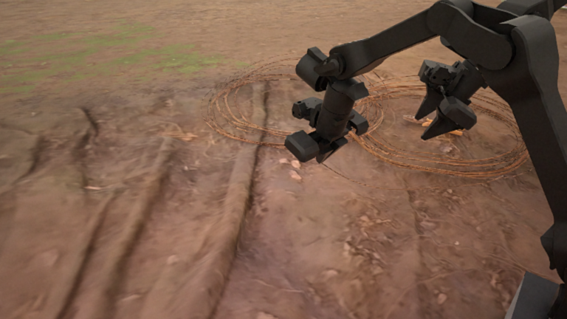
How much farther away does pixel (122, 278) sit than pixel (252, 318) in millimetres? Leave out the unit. 97
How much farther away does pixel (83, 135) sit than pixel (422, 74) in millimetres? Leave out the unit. 502
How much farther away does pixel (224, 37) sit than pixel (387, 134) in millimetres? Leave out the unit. 1126
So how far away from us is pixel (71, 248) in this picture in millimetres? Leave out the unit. 748
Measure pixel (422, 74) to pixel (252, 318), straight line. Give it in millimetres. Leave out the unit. 530
